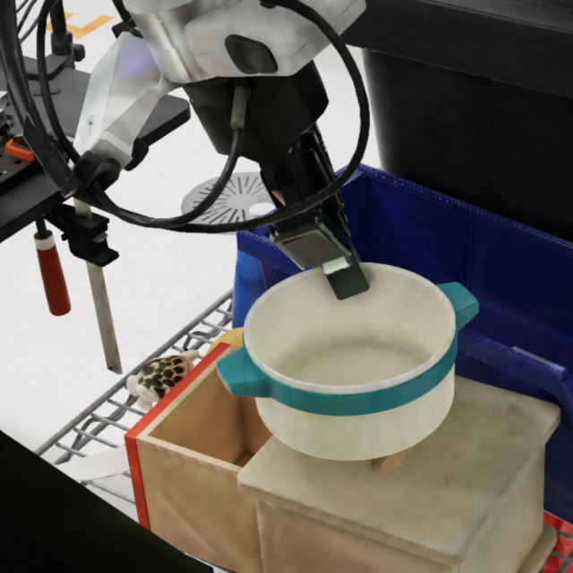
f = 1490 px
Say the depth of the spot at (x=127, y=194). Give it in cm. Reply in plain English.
Maybe 289 centimetres.
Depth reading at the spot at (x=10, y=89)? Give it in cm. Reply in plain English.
It's roughly 80 centimetres from the lens.
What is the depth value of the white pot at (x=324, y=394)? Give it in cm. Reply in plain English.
Around 83 centimetres.
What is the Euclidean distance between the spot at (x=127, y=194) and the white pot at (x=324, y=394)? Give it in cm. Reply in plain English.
I'd say 210 centimetres.
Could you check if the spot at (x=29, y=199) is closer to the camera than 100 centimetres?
No.
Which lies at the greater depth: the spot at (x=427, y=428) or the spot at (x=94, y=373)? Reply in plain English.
It's the spot at (x=94, y=373).
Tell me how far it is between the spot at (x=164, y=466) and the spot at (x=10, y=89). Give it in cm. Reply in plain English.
Looks like 28 centimetres.
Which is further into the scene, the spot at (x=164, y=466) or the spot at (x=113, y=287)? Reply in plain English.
Looks like the spot at (x=113, y=287).
